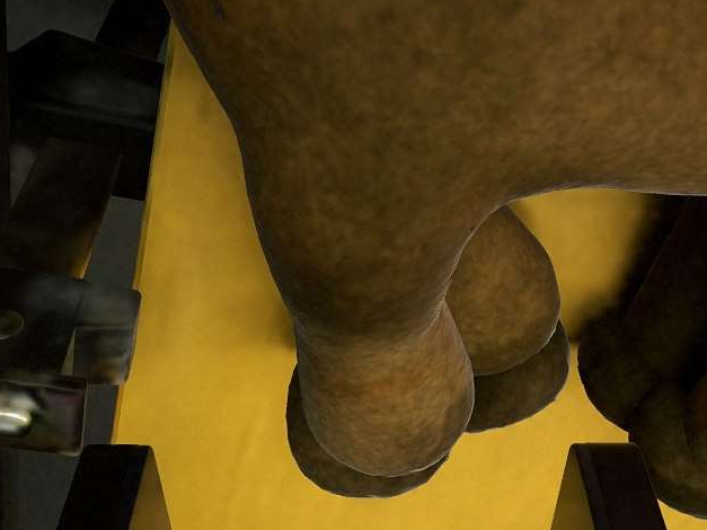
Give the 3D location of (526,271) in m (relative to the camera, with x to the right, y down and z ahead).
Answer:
(0.030, 0.001, 0.150)

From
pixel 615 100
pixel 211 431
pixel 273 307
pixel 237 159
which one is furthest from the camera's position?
pixel 211 431

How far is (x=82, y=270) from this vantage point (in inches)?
6.28

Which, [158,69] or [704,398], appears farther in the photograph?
[158,69]

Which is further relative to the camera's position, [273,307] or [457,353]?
[273,307]

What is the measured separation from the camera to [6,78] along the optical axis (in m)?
0.163

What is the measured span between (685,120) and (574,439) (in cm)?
13.8

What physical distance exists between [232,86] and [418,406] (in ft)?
0.205

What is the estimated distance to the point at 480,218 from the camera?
10.2 centimetres

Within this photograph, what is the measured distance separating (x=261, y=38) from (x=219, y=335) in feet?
0.362

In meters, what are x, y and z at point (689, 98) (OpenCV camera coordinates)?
(0.034, -0.017, 0.088)

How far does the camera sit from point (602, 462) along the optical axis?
0.283 ft

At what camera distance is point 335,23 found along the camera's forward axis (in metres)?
0.082

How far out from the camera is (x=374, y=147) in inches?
3.55

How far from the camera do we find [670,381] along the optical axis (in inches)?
6.47

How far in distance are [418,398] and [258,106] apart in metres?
0.058

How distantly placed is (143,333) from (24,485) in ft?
4.238

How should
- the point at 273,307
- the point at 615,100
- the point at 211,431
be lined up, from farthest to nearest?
the point at 211,431, the point at 273,307, the point at 615,100

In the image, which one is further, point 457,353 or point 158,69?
point 158,69

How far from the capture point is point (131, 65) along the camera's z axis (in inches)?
8.13

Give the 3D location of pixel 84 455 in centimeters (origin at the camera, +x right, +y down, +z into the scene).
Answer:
(-2.7, 1.9, 8.7)

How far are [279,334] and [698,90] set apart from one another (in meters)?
0.118

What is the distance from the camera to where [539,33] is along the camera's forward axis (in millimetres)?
82
